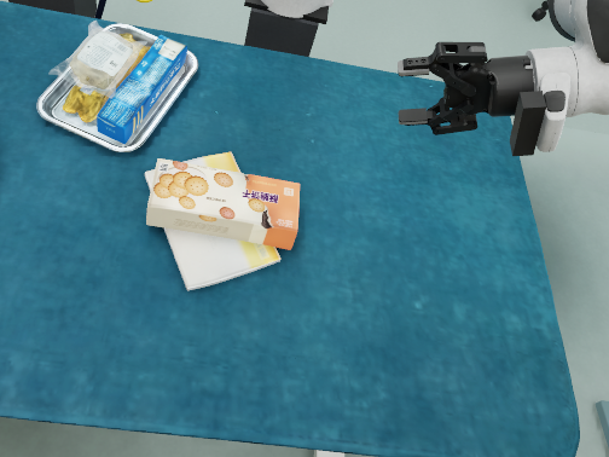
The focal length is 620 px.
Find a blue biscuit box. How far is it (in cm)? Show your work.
Location: (132, 111)
Edge pixels: (126, 77), (158, 100)
Apparent size = √((158 - 126)² + (100 - 77)²) = 39 px
Actual size ≈ 6.4 cm
Distance from the camera = focal length × actual size / apparent size = 620 × 6.4 / 39 = 101.7 cm
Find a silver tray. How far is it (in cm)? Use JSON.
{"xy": [160, 109], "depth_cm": 105.1}
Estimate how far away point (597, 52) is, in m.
0.73
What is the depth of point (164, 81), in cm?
106.0
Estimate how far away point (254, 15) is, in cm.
125.8
